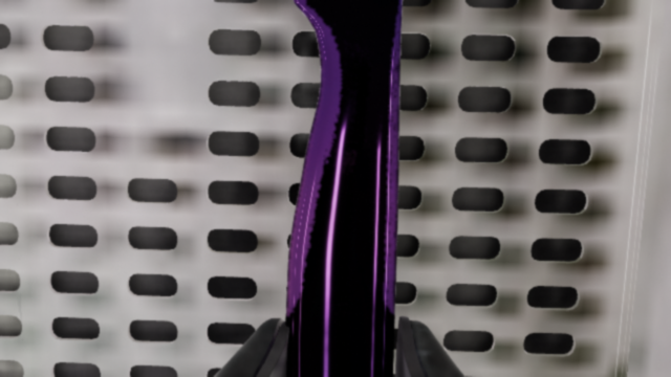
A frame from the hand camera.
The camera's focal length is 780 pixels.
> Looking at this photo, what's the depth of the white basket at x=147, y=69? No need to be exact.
15 cm
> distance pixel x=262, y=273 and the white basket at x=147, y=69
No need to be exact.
4 cm
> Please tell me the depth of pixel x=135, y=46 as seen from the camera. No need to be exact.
15 cm
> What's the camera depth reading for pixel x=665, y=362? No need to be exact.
14 cm
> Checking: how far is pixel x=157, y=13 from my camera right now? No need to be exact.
15 cm
